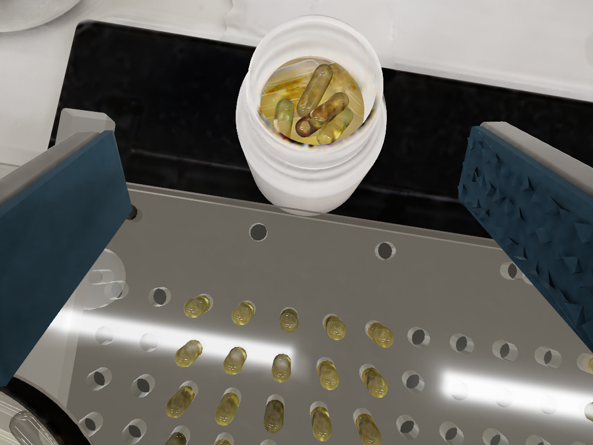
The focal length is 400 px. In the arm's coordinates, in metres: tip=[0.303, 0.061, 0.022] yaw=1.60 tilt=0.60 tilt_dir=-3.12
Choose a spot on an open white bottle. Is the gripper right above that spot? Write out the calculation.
Open white bottle: pixel (322, 169)
Where the gripper would land: (292, 192)
Offset right in the picture ≈ 0.009 m
Offset up in the picture ≈ 0.006 m
Picture right, in the arm's axes = (cos(yaw), sin(yaw)) = (cos(1.60), sin(1.60)) = (-0.029, 1.000)
Picture up, in the arm's axes = (-sin(yaw), cos(yaw)) = (-1.000, -0.029)
Move = offset right * picture right + offset up * picture up = 0.009 * (-0.029, 1.000) + 0.006 * (-1.000, -0.029) = (-0.006, 0.009) m
Goal = tip + move = (0.303, 0.061) + (-0.006, 0.009) = (0.297, 0.070) m
Length of the move = sqrt((-0.006)^2 + 0.009^2) = 0.011 m
Lined up (within 0.02 m)? 0.011 < 0.02, so yes
